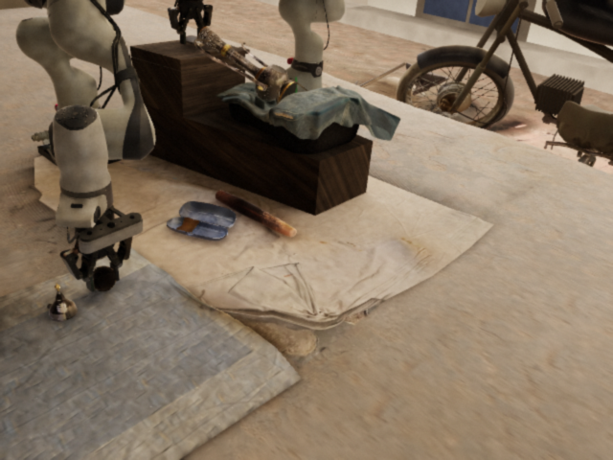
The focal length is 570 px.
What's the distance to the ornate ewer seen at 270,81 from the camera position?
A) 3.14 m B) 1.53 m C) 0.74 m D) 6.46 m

B)

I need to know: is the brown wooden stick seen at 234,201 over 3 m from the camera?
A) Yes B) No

B)

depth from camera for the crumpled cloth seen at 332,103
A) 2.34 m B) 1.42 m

B)

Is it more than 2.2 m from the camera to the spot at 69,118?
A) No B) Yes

A)

